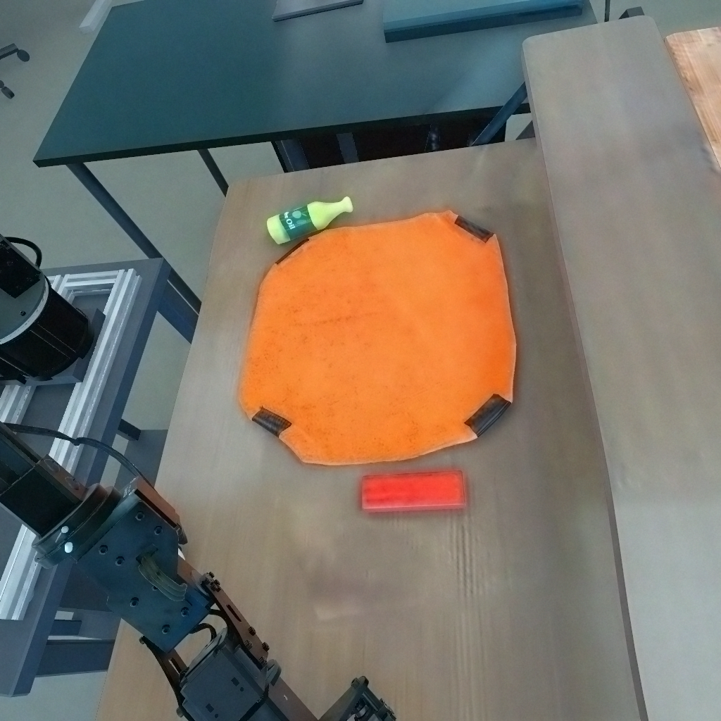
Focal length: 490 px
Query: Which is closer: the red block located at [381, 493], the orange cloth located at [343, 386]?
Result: red block
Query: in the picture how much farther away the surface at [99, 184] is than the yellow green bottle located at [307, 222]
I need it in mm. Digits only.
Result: 520
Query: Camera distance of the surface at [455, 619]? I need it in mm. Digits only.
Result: 377
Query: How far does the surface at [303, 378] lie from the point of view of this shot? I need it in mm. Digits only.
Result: 510
